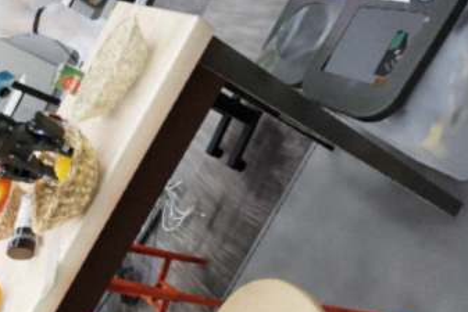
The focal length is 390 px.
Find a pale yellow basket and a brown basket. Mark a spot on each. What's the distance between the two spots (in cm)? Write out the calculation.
Pale yellow basket: pixel (134, 45), depth ≈ 67.3 cm
Brown basket: pixel (89, 183), depth ≈ 59.7 cm
Offset across the image ≈ 23.3 cm
Depth offset = 67.3 - 59.7 = 7.6 cm
Total distance = √(offset across the image² + depth offset²) = √(23.3² + 7.6²) = 24.5 cm
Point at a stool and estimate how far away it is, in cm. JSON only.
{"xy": [161, 293], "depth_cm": 152.6}
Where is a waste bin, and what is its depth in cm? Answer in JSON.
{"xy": [410, 92], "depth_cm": 82.0}
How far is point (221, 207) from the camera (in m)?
1.988
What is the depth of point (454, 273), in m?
1.073
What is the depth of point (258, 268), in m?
1.630
